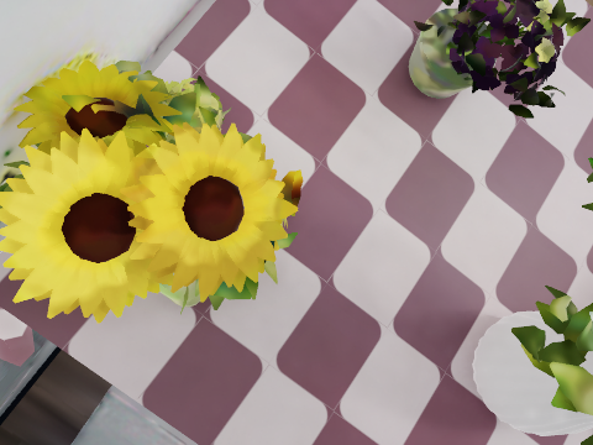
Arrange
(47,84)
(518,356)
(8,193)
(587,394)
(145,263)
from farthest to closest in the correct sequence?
(518,356)
(47,84)
(145,263)
(8,193)
(587,394)

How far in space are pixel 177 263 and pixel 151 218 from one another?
36 millimetres

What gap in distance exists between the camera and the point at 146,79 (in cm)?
42.3

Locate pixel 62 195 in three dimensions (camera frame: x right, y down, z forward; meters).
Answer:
(-0.137, -0.016, 0.341)

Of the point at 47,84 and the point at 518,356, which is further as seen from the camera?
the point at 518,356

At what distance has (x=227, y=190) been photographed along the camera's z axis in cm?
37.8

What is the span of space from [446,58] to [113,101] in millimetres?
294

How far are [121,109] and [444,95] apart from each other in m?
0.31

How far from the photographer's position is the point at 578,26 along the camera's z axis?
1.412 ft

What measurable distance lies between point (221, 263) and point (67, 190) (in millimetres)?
103

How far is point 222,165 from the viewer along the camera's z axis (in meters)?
0.37

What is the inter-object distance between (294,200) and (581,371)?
22.2 centimetres

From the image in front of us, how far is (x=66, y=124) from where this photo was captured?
389mm

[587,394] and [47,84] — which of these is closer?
[587,394]

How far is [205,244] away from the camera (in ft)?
1.23

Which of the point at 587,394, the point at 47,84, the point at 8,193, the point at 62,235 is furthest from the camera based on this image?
the point at 47,84

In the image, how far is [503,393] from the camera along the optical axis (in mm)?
454

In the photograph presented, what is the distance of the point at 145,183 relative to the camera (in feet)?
1.14

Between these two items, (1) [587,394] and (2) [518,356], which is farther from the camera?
(2) [518,356]

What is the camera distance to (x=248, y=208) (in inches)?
15.40

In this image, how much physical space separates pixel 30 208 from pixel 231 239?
0.401 feet

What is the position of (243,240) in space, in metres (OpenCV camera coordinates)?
(-0.036, 0.012, 0.386)

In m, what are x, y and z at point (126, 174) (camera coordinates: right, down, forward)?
(-0.104, -0.029, 0.353)
